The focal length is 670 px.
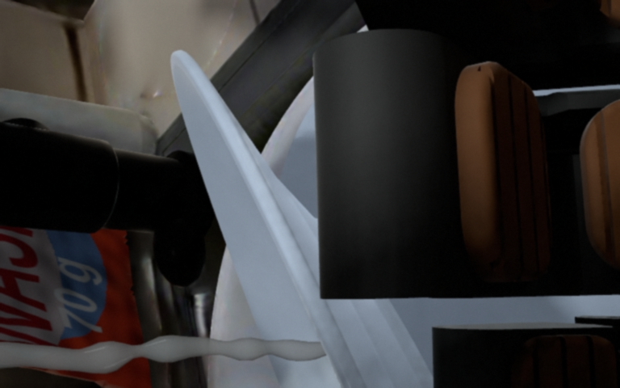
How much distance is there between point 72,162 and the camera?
299mm

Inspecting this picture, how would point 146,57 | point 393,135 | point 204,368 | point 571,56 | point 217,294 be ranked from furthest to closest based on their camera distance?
point 146,57
point 204,368
point 217,294
point 571,56
point 393,135

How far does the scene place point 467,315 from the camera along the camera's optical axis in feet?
0.789

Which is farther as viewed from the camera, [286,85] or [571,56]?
[286,85]

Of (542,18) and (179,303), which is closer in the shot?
(542,18)

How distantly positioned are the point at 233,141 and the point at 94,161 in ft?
0.713

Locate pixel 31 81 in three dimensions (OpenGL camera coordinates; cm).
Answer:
(-19.0, 7.7, -46.0)

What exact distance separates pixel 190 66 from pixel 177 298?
0.815ft

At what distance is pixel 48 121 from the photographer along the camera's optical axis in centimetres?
35.7

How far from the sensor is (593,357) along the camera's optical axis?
8.2 cm

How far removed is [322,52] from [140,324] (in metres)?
0.364

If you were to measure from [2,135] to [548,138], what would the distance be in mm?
262

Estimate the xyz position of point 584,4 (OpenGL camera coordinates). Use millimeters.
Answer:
(28, 19, -68)

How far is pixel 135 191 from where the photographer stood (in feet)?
1.050

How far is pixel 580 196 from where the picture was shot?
6.7 cm

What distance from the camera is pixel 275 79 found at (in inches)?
12.52

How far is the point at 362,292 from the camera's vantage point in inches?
1.85

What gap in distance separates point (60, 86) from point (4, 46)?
4.4 cm

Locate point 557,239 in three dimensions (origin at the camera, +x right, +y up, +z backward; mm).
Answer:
(25, -5, -69)

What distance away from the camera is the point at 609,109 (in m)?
0.066

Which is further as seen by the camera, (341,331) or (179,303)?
(179,303)

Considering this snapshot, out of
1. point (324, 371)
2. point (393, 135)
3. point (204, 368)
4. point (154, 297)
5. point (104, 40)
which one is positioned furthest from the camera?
point (104, 40)

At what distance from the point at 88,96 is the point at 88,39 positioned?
1.99 inches
